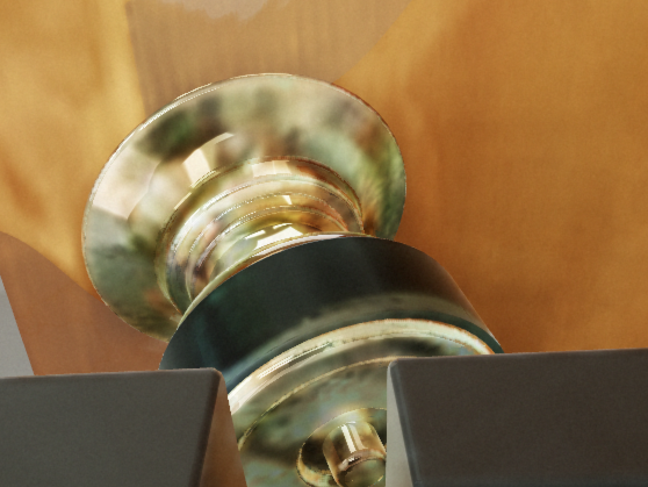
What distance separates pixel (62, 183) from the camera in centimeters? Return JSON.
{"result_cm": 17.9}

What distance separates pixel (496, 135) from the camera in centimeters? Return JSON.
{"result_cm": 20.7}

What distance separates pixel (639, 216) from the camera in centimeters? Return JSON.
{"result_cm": 23.7}

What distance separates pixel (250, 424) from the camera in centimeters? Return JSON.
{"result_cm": 14.0}

